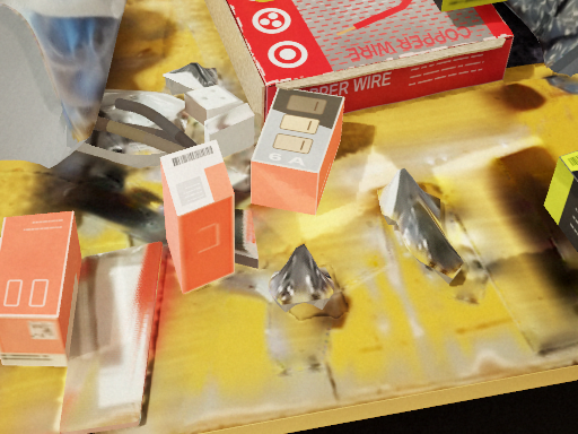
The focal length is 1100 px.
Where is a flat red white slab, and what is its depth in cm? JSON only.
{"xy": [103, 345], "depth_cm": 77.9}
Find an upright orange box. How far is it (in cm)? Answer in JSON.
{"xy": [190, 235], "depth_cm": 77.4}
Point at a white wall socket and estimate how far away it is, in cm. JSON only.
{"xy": [222, 110], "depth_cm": 89.7}
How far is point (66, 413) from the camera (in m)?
0.743
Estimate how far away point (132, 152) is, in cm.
89.1
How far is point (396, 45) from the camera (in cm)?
92.6
